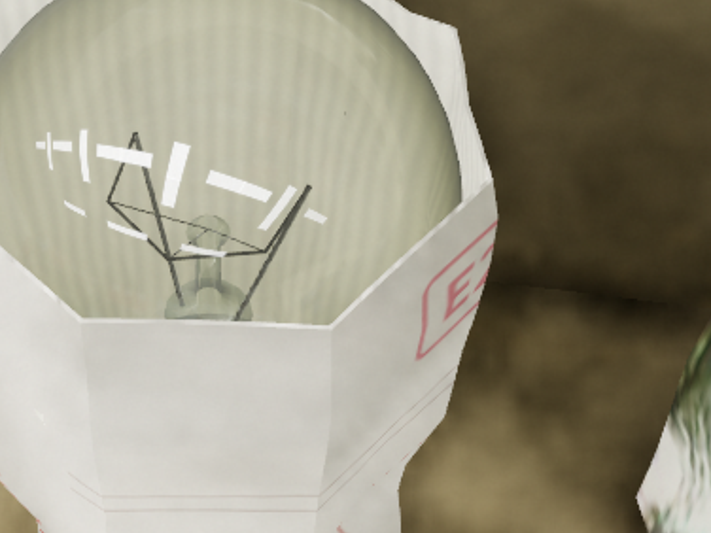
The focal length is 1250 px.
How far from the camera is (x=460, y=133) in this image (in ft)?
0.390

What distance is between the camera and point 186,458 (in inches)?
4.24

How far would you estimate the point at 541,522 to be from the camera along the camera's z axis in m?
0.175

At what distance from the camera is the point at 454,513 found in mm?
174

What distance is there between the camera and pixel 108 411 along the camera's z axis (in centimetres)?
10.1

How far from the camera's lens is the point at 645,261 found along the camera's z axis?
191mm

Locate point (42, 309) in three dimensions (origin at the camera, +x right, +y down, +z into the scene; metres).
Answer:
(-0.024, 0.003, 0.096)

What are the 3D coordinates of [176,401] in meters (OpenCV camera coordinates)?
(-0.014, 0.011, 0.101)

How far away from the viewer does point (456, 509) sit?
17.5cm

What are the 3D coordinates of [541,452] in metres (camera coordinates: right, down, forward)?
(0.026, 0.026, 0.181)

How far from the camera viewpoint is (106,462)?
0.108 m

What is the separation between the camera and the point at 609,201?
18.1cm

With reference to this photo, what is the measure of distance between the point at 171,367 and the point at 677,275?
0.374 ft
